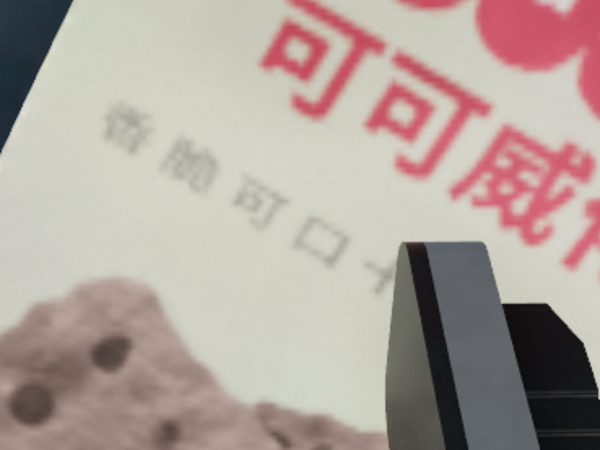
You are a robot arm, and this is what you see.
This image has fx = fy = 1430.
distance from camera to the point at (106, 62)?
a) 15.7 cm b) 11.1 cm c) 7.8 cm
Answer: a
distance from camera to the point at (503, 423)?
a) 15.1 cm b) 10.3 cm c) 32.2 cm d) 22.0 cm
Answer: b
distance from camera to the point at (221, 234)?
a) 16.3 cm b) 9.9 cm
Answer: a
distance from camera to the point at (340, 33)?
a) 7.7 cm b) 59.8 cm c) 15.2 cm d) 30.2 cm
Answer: c
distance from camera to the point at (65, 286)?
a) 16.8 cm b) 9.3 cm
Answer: a
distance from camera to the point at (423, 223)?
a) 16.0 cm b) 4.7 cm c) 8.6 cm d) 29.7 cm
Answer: a
